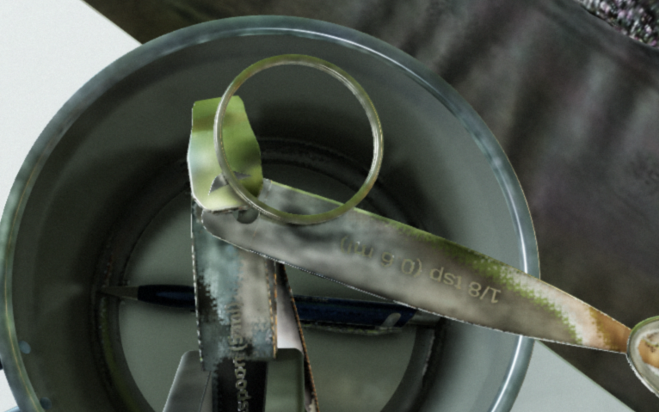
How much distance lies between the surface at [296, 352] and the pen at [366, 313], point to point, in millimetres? 191
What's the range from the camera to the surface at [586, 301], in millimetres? 584
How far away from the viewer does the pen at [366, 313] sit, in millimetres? 342
